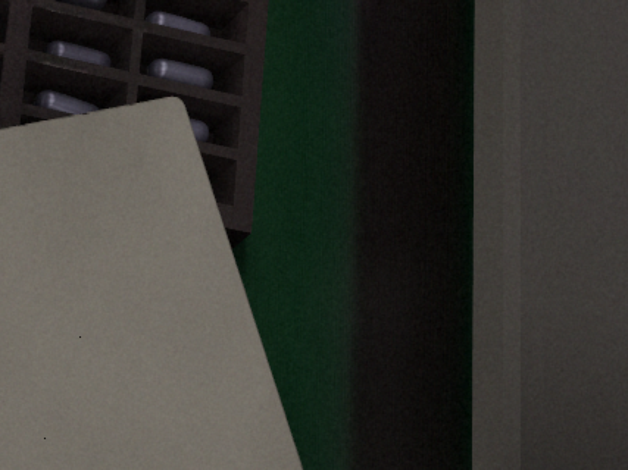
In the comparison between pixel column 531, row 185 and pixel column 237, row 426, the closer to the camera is pixel column 531, row 185.
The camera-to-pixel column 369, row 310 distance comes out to 2.71 meters.
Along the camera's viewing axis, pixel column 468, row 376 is 2.73 meters out.
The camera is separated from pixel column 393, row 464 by 2.67 meters.
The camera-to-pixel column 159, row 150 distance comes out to 2.58 meters.
